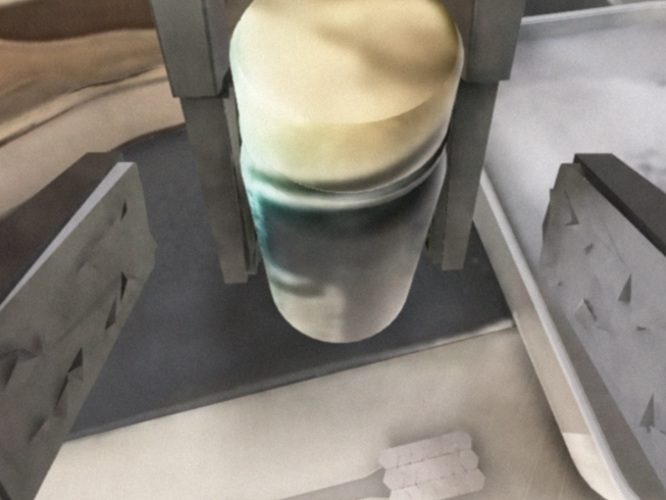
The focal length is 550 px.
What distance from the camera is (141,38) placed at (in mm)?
189

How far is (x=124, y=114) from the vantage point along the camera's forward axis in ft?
0.705

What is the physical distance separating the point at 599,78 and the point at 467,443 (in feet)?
0.475

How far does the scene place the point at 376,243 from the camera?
3.41 inches

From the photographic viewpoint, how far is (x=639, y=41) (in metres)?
0.218

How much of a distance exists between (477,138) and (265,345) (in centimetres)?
12.1

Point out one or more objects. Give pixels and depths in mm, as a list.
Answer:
- toothbrush (414,478): 163 mm

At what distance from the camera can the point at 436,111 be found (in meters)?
0.068

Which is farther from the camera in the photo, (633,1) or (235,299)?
(633,1)

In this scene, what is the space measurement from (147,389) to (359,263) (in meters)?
0.126

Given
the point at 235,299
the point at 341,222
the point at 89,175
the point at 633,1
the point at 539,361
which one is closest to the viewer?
the point at 89,175

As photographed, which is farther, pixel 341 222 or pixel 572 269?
pixel 341 222

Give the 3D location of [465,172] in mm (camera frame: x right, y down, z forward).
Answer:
(25, -14, 102)

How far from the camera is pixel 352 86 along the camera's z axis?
0.067 meters

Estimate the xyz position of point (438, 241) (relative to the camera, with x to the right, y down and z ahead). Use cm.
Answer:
(2.1, -0.2, 11.1)

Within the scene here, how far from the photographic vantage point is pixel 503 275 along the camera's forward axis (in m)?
0.194

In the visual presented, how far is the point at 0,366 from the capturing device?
0.130 feet

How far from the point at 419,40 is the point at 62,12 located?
146mm
